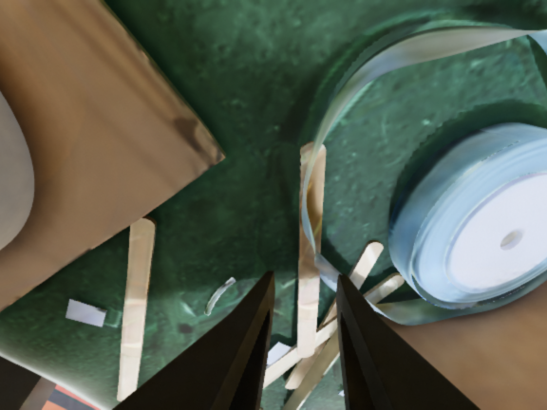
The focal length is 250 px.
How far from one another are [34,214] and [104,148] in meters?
0.03

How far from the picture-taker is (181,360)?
0.06m

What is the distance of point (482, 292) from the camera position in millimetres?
113

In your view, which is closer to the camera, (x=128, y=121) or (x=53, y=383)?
(x=128, y=121)

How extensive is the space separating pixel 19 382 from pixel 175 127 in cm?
44.8

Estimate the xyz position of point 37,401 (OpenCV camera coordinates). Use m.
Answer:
(-0.312, 0.267, 0.379)

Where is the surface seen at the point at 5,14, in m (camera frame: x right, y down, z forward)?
(-0.062, -0.045, 0.067)

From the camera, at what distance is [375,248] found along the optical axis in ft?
0.38

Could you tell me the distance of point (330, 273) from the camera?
10.7 centimetres

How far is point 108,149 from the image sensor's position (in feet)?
0.28

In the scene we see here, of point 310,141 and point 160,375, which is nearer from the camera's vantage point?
point 160,375

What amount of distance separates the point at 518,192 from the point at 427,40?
0.206 ft

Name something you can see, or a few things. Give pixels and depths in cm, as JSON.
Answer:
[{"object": "loose craft stick", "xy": [365, 266], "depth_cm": 11.9}, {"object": "white paper scrap", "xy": [98, 313], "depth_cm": 11.7}, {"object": "wooden craft stick", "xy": [299, 399], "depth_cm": 15.9}, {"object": "light blue ribbon spool", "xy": [474, 256], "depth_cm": 9.7}]

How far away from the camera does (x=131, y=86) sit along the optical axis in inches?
2.99

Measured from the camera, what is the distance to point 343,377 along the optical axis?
8.7 cm

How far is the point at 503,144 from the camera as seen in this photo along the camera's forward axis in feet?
0.25

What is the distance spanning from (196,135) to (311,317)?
102 mm
